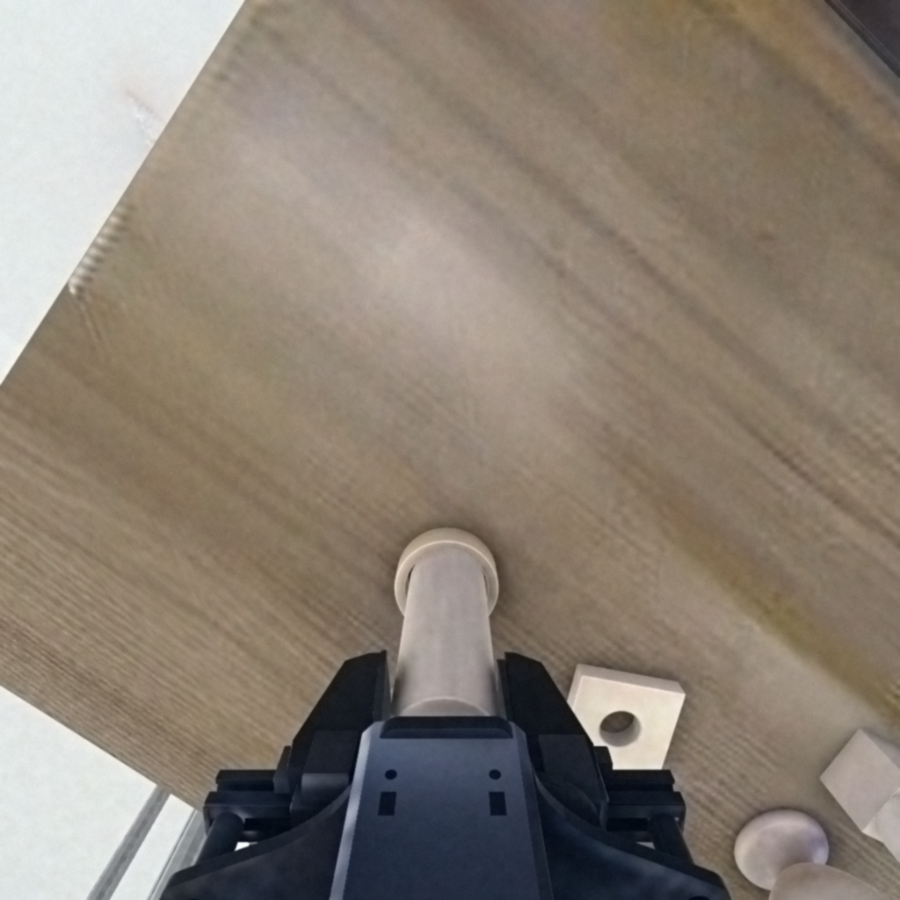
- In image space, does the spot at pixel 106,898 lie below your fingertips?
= yes
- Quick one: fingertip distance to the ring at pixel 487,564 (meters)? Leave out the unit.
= 0.069
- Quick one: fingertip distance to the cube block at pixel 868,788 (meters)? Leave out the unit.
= 0.206
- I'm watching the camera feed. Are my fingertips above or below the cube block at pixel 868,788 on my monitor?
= above
